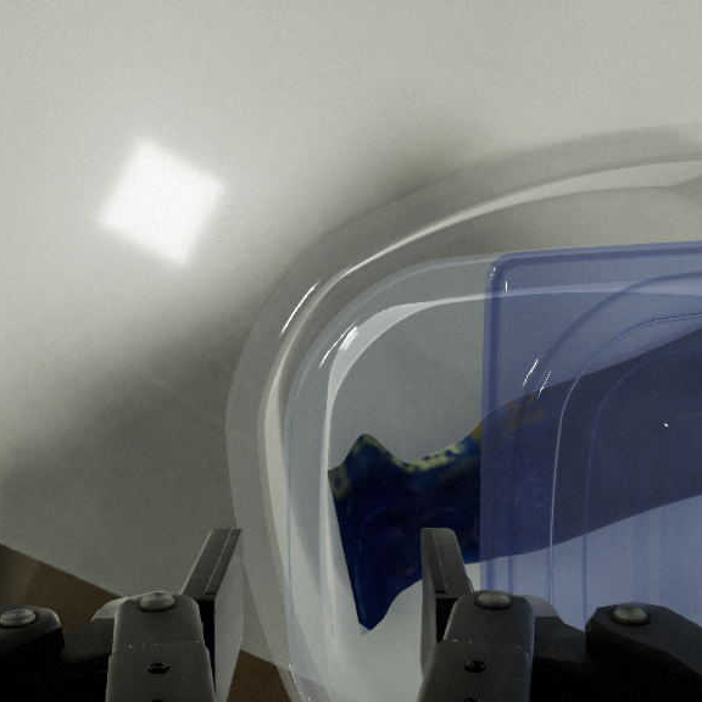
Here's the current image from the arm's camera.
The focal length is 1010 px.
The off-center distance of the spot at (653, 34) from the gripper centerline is 3.3 in right.
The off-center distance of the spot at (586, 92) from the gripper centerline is 2.6 in right.
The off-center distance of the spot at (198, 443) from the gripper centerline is 1.5 in left.
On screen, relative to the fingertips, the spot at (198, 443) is higher.
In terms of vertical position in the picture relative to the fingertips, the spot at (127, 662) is further down.
